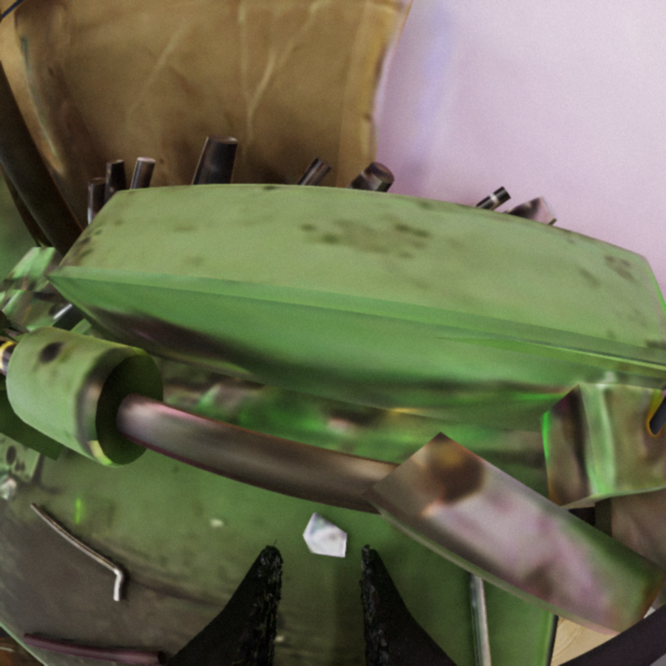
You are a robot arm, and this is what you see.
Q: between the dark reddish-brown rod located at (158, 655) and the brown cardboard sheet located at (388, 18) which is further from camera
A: the brown cardboard sheet
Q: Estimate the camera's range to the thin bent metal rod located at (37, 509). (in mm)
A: about 112 millimetres
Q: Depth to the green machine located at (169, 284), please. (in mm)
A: about 76 millimetres
